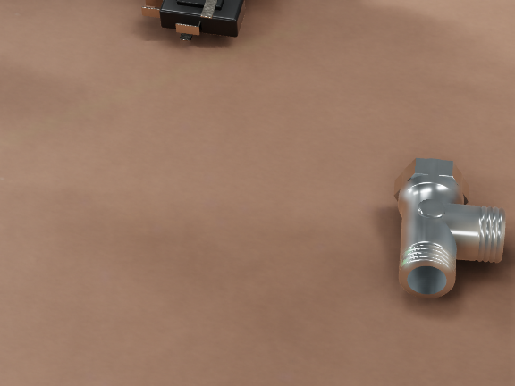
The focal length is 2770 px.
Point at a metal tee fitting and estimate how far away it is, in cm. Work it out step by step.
Pixel: (423, 190)
Edge pixels: (401, 229), (505, 223)
Size in pixels = √((505 − 401)² + (229 − 223)²) = 104 px
Actual size ≈ 3.8 cm
Depth = focal length × actual size / size in pixels = 2770 × 3.8 / 104 = 101.2 cm
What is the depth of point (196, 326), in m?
1.013
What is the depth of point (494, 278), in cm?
102.9
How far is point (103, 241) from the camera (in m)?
1.051
